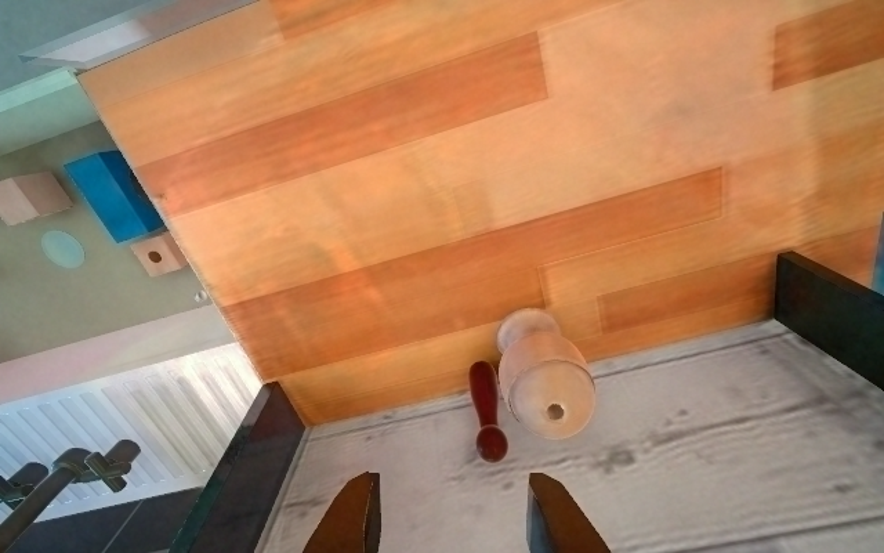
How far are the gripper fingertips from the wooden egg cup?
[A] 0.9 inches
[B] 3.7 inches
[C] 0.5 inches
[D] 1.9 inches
[B] 3.7 inches
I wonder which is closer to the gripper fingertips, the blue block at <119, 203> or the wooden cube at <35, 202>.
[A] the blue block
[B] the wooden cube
[A] the blue block
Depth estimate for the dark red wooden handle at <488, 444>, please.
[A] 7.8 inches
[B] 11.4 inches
[A] 7.8 inches
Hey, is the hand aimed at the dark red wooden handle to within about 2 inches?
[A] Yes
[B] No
[A] Yes
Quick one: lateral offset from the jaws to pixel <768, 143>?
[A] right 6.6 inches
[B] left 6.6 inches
[A] right 6.6 inches
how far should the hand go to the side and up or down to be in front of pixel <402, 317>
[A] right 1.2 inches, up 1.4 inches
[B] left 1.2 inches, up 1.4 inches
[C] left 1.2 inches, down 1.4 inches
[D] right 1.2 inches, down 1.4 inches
[B] left 1.2 inches, up 1.4 inches
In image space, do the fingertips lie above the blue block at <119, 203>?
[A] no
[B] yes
[A] no
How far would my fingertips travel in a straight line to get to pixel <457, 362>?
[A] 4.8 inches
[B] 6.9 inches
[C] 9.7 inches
[A] 4.8 inches
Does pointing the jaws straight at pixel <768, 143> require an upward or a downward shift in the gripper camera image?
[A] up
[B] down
[A] up
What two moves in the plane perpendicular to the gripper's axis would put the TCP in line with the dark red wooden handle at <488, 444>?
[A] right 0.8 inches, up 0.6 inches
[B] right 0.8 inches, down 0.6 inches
[B] right 0.8 inches, down 0.6 inches
